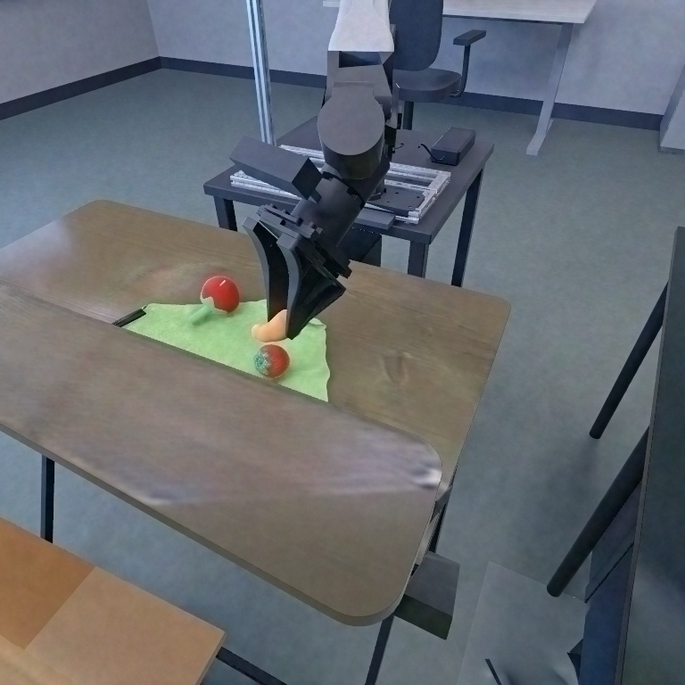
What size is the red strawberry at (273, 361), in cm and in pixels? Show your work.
True size ≈ 4.1 cm
Edges: (257, 351), (286, 370)
Size in the image = √((286 − 257)² + (370 − 351)²) = 35 px
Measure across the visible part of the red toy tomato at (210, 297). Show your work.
True size ≈ 4.3 cm
Edges: (205, 282), (216, 313)
Size in the image = √((216 − 205)² + (313 − 282)²) = 33 px
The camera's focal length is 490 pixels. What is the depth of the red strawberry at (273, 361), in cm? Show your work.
Distance = focal length × true size / size in the image = 490 × 4.1 / 35 = 57.4 cm
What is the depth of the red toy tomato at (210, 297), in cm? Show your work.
Distance = focal length × true size / size in the image = 490 × 4.3 / 33 = 63.8 cm
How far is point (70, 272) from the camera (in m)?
0.767
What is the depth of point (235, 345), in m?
0.632
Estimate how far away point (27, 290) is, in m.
0.731
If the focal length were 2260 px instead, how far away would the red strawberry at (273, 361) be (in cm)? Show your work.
Distance = focal length × true size / size in the image = 2260 × 4.1 / 35 = 264.7 cm
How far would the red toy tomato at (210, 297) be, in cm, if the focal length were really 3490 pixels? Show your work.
Distance = focal length × true size / size in the image = 3490 × 4.3 / 33 = 454.8 cm
